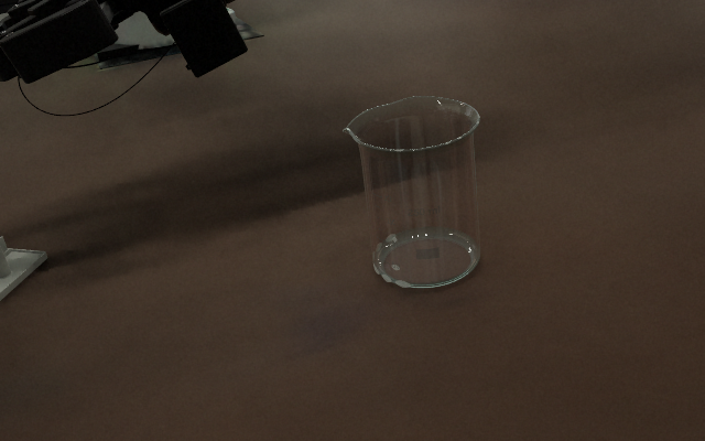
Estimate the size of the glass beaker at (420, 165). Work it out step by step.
Actual size ~ 11.8 cm
Edge pixels: (405, 98), (448, 284)
Size in pixels = sqrt((448 - 405)**2 + (284 - 98)**2) = 191 px
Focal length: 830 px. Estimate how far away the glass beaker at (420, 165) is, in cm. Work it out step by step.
Distance = focal length * actual size / size in pixels = 830 * 11.8 / 191 = 51.3 cm
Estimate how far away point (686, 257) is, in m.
0.499
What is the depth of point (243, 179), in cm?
67.1
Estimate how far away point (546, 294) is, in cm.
48.3
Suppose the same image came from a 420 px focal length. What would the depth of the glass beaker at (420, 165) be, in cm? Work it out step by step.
Distance = focal length * actual size / size in pixels = 420 * 11.8 / 191 = 25.9 cm
